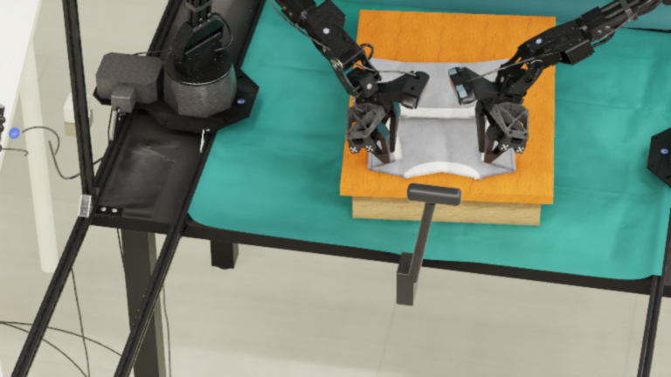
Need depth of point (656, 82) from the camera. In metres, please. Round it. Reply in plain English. The camera is separated from point (656, 82) by 4.6 m.
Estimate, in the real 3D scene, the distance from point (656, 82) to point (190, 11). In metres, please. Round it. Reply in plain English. The actual distance between point (656, 82) and point (190, 11) is close to 0.9 m.
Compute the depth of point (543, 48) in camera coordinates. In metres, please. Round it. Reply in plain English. Measured from the camera, point (543, 48) is 4.1 m away.
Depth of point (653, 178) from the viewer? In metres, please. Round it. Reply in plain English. The image puts point (653, 178) at a depth of 4.4 m.
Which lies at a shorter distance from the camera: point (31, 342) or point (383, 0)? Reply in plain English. Of point (31, 342) and point (383, 0), the camera is closer to point (31, 342).
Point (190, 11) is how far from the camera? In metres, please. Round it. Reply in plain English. The distance from the camera to point (190, 11) is 4.4 m.
